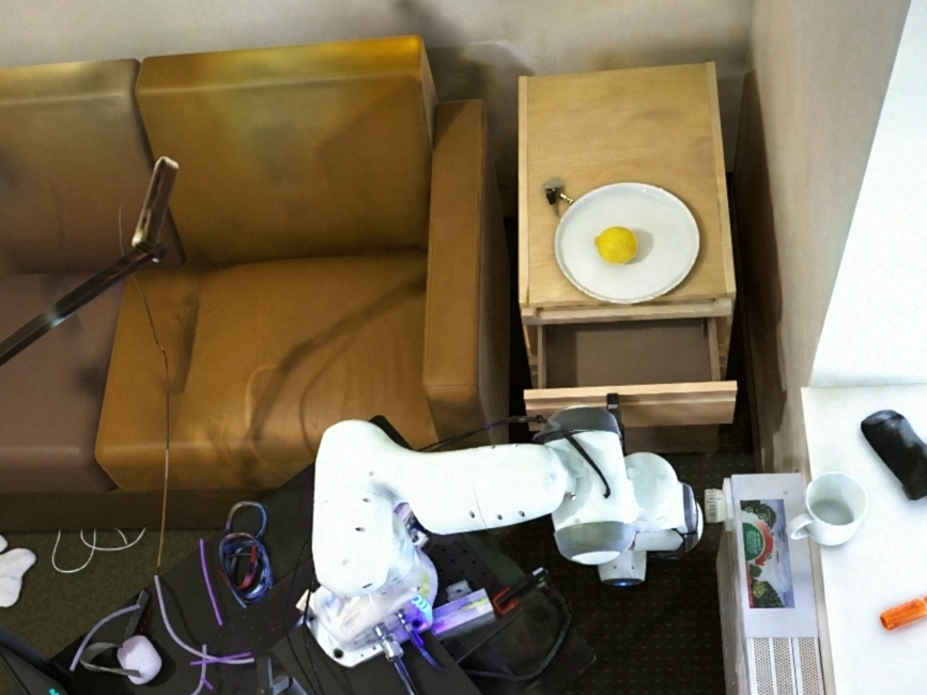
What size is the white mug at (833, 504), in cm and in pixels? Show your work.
Actual size ≈ 12.0 cm
Edges: (815, 540), (849, 475)
Size in the image = √((849 − 815)² + (540 − 475)²) = 73 px
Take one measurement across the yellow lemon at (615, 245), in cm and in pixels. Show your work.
Actual size ≈ 7.5 cm
Edges: (595, 245), (636, 245)
Size in the image = 636 − 595 = 41 px
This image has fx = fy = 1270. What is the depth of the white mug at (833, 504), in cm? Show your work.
Distance = focal length × actual size ÷ size in the image = 1270 × 12.0 ÷ 73 = 208.8 cm
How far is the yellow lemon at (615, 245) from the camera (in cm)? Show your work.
Distance = focal length × actual size ÷ size in the image = 1270 × 7.5 ÷ 41 = 232.3 cm
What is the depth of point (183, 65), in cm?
259.9
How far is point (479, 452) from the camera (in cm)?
169.4
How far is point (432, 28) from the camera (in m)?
2.761
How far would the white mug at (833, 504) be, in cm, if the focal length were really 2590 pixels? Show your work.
Distance = focal length × actual size ÷ size in the image = 2590 × 12.0 ÷ 73 = 425.8 cm
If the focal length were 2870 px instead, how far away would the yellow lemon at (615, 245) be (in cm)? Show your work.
Distance = focal length × actual size ÷ size in the image = 2870 × 7.5 ÷ 41 = 525.0 cm
